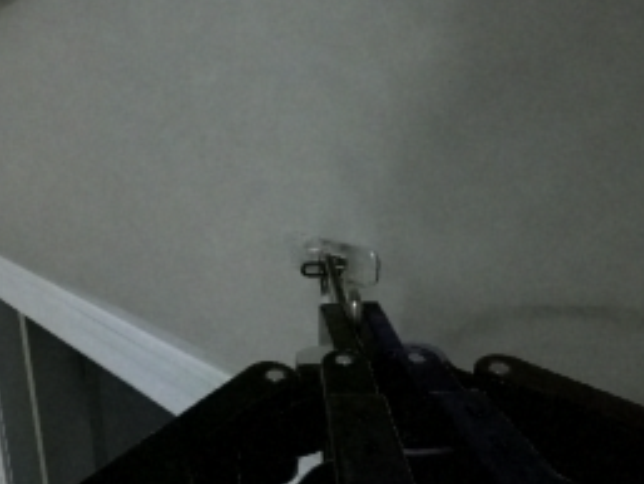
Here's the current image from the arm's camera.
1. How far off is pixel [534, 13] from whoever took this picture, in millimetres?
The distance from the camera to pixel [534, 13] is 162 millimetres.
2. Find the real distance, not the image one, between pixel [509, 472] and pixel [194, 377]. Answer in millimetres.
As the crow flies, pixel [509, 472] to pixel [194, 377] is 240 millimetres.
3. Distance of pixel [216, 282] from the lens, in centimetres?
From where the picture was taken, pixel [216, 282] is about 27.6 centimetres away.
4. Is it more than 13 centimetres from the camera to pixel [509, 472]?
no
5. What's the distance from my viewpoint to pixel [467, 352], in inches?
The depth of pixel [467, 352] is 7.7 inches.
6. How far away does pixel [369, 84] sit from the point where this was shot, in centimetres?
The distance from the camera to pixel [369, 84] is 19.8 centimetres.
